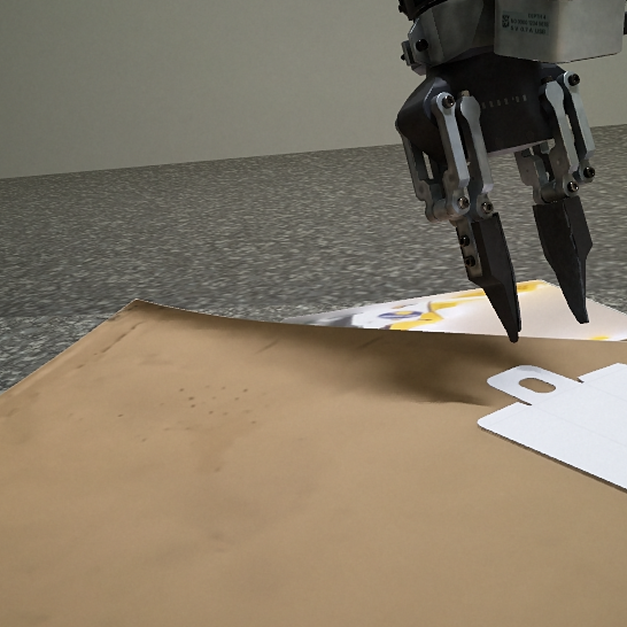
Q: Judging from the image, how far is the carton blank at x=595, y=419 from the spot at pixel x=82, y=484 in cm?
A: Estimated: 23.9 centimeters.
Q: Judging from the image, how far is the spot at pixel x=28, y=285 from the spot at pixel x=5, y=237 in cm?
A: Estimated: 48.4 centimeters.
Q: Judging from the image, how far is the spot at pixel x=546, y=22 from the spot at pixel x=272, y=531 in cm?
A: Estimated: 23.3 centimeters.
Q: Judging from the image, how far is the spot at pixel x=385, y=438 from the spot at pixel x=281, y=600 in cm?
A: Estimated: 12.1 centimeters.
